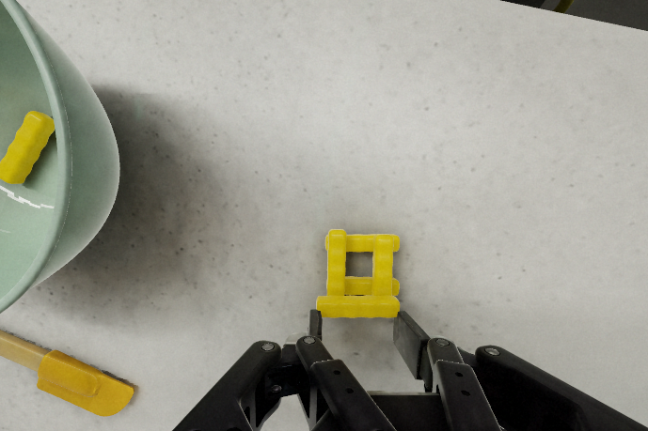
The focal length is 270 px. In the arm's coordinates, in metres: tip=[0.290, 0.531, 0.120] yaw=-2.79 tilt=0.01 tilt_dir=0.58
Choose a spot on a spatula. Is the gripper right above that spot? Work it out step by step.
Spatula: pixel (86, 390)
Going straight down, the gripper lands at: (349, 303)
Offset right in the image ≈ -0.198 m
Offset up in the image ≈ -0.071 m
Image right, in the arm's axes = (cos(yaw), sin(yaw)) = (cos(-2.79), sin(-2.79)) = (-0.939, -0.344)
Image up, in the arm's axes = (-sin(yaw), cos(yaw)) = (0.344, -0.939)
Move = offset right × image right + offset up × image up = -0.198 × (-0.939, -0.344) + (-0.071) × (0.344, -0.939) = (0.161, 0.135) m
Target = tip + move = (0.290, 0.531) + (0.161, 0.135) = (0.451, 0.666) m
Distance to move = √(0.161² + 0.135²) = 0.210 m
Lined up (within 0.02 m)? 0.210 ≥ 0.02, so no
